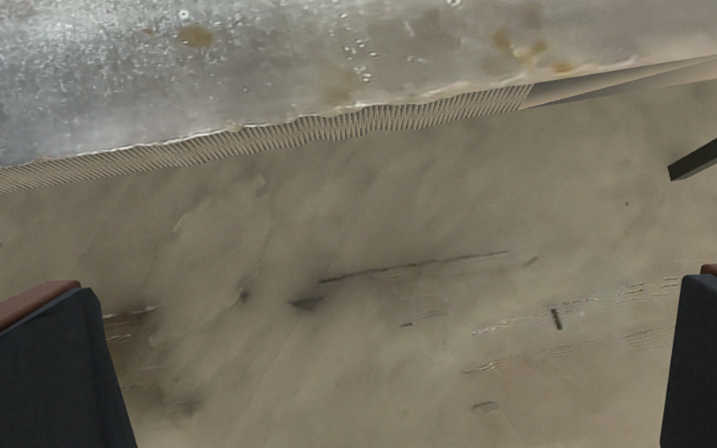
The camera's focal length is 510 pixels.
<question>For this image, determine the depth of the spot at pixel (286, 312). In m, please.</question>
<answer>Approximately 1.24 meters.</answer>
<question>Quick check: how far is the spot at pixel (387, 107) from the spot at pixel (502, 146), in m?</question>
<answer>Approximately 1.03 meters.</answer>
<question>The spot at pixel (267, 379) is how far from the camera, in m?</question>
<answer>Approximately 1.21 meters.</answer>
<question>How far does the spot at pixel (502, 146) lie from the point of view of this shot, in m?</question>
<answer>Approximately 1.29 meters.</answer>
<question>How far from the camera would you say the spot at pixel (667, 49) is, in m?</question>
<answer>Approximately 0.31 meters.</answer>
